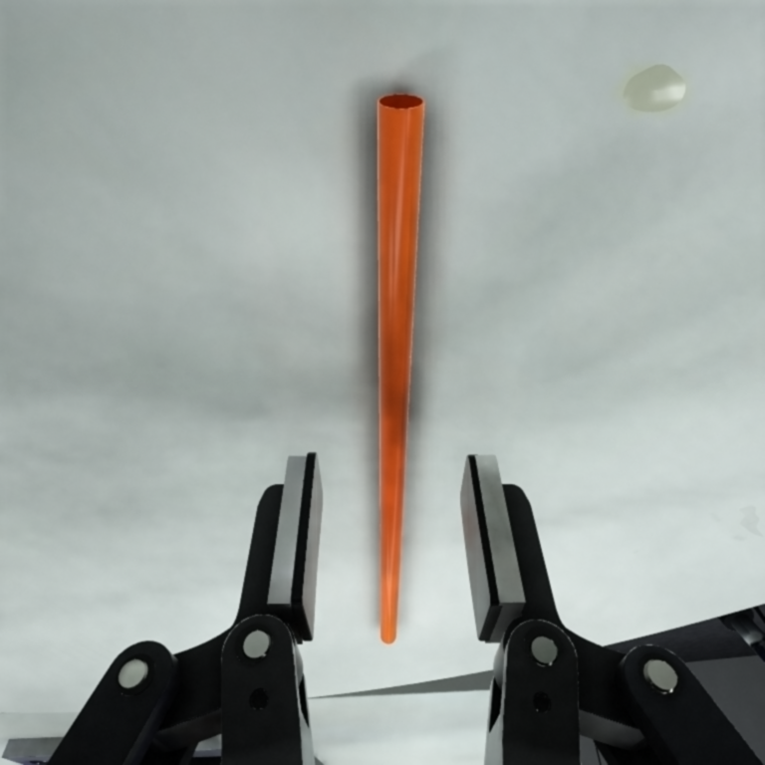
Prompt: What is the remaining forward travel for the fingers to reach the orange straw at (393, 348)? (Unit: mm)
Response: approx. 15 mm

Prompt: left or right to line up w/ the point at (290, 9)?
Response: left

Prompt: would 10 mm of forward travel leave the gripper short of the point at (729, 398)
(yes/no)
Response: yes

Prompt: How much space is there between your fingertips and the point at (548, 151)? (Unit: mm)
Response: approx. 80 mm

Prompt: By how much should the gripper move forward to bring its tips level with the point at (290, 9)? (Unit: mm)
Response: approx. 23 mm

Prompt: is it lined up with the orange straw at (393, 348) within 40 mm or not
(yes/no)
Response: yes

